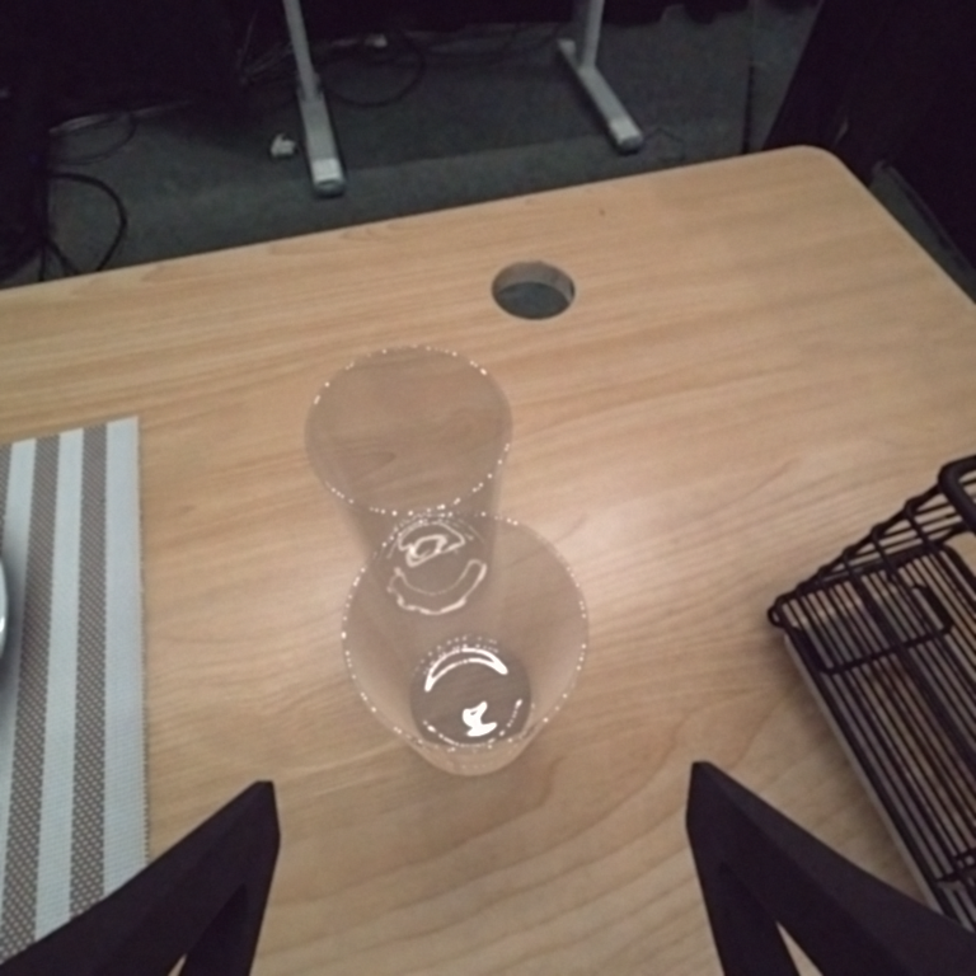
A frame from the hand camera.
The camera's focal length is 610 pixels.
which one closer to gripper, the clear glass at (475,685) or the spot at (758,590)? That would be the clear glass at (475,685).
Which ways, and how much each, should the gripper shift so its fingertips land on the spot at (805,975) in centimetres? I'd say 10.9 cm right, 13.7 cm down and 6.1 cm forward.
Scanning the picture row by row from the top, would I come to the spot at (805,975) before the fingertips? No.
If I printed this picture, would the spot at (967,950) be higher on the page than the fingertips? No.
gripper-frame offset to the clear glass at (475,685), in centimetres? The fingertips will meet the clear glass at (475,685) after a gripper-frame move of 0.2 cm left, 6.6 cm down and 12.5 cm forward.
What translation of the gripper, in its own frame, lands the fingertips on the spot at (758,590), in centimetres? The hand-frame displacement from the fingertips to the spot at (758,590) is 12.4 cm right, 4.4 cm down and 16.1 cm forward.
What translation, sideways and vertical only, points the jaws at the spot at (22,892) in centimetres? The offset is 16.1 cm left and 11.7 cm down.
